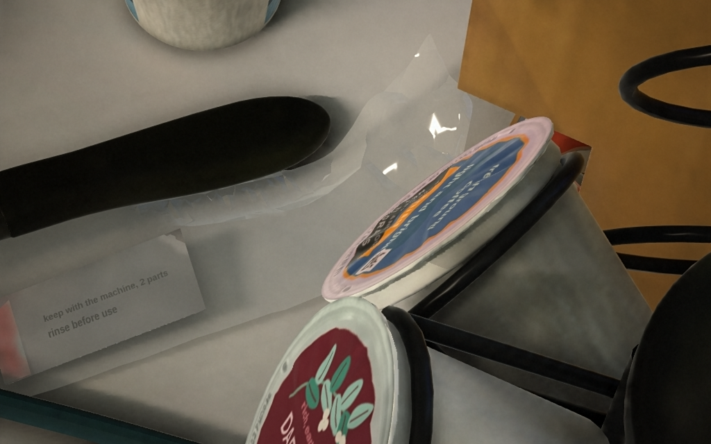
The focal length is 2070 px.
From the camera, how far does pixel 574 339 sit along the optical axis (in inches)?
13.73

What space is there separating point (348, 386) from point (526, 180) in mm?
60

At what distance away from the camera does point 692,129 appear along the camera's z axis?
531 millimetres

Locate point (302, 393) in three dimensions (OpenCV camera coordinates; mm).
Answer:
(-8, 26, 317)

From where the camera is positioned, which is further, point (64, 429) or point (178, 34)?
point (178, 34)

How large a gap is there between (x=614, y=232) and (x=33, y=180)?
309mm

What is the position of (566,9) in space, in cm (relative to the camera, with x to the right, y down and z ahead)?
(5.2, -5.3, 51.4)

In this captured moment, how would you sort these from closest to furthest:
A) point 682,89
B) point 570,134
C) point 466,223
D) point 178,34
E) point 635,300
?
point 466,223
point 635,300
point 682,89
point 570,134
point 178,34

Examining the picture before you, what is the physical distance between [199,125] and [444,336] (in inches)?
14.72

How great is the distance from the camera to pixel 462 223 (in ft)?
1.111

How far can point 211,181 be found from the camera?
26.59 inches

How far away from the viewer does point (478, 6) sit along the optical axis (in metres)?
0.530

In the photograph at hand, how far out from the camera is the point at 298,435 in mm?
313

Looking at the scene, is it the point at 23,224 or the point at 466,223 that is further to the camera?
the point at 23,224

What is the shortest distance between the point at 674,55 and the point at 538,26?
0.194 m

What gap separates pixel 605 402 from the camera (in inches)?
13.90

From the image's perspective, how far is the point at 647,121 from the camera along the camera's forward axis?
1.762ft
